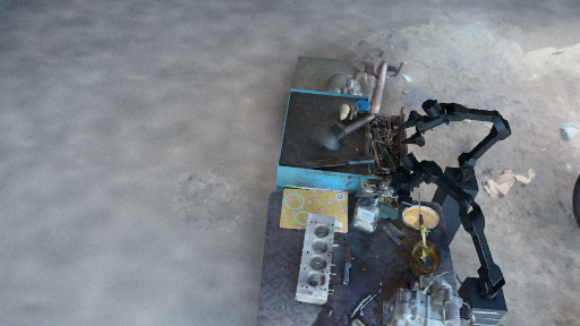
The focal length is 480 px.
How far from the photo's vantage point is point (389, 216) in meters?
2.218

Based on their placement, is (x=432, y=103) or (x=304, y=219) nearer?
(x=432, y=103)

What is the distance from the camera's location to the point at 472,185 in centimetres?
238.2

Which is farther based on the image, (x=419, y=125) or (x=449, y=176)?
(x=449, y=176)

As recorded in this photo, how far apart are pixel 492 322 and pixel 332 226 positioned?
77.9 centimetres

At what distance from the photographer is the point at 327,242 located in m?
1.975

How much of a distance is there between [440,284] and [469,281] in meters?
0.344

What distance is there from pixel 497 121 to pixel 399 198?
54.7 cm

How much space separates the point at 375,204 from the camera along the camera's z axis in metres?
2.029

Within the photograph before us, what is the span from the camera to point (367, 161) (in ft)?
7.364

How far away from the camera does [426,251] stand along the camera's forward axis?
206.3 centimetres

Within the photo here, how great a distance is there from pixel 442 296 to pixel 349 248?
485 mm

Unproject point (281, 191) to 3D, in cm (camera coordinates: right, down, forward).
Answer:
(-4.2, 14.1, 237.4)

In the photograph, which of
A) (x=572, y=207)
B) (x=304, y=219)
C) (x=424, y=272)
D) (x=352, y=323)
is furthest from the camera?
(x=572, y=207)

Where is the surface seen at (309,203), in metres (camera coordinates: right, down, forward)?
(0.092, 0.187, 2.256)

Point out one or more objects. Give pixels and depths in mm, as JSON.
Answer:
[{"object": "brown round tin", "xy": [415, 256], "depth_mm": 2087}]

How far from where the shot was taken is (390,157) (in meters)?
2.380

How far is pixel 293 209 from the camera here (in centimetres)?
222.6
